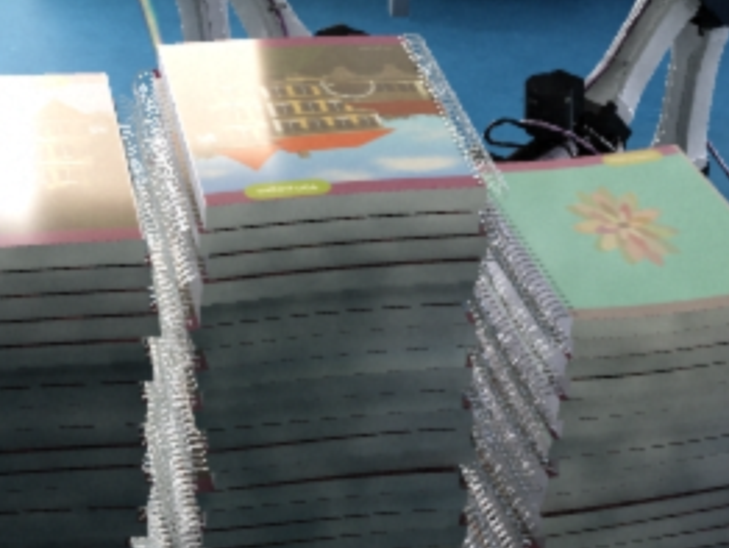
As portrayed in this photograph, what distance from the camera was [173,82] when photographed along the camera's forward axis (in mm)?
1670

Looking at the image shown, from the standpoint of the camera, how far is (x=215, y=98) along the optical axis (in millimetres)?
1642

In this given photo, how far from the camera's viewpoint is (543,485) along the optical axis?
5.683 ft

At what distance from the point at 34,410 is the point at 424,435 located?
12.01 inches

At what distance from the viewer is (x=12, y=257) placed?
147.8 centimetres

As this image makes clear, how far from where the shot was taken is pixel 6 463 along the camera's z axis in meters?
1.56

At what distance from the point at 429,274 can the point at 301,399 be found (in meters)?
0.14

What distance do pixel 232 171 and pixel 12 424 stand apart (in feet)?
0.82

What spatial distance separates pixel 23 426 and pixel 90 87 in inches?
12.37

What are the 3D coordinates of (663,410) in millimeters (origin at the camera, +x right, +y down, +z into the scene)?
(254, 116, 1714)

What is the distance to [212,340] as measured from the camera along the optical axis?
1.54 metres

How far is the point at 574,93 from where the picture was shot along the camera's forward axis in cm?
232.6

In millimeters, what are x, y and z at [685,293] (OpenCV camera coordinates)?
(269, 16, 1689)

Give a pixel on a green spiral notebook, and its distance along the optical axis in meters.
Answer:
[585, 243], 1.761 meters

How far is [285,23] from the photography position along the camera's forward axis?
2.47 m
